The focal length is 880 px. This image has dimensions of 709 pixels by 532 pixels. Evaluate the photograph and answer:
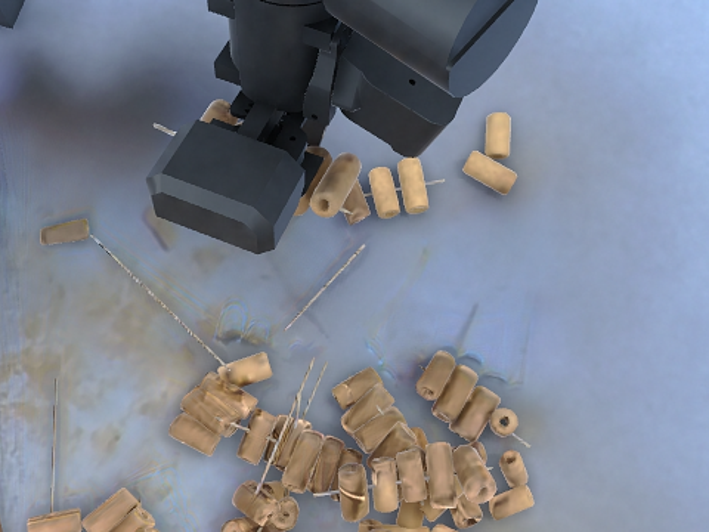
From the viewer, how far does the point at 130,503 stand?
0.65 m

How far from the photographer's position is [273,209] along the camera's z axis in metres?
0.38

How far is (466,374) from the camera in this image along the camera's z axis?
698 millimetres

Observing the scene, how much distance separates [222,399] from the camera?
0.68m

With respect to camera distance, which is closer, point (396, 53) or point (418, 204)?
point (396, 53)

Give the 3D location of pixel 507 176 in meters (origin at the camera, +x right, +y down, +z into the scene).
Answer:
(0.130, -0.076, 0.747)

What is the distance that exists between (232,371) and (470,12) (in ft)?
1.48

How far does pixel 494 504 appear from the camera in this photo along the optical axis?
684 mm

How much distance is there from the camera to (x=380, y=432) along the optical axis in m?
0.67

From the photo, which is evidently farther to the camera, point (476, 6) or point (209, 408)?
point (209, 408)

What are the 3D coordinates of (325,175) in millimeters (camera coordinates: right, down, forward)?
(-16, -51, 492)

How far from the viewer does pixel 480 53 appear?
12.52 inches

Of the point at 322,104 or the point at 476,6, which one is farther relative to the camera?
the point at 322,104

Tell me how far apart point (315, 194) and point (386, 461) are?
233 mm

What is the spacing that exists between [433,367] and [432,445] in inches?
3.21

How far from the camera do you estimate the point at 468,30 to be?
0.987 ft

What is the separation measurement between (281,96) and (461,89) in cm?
10.8
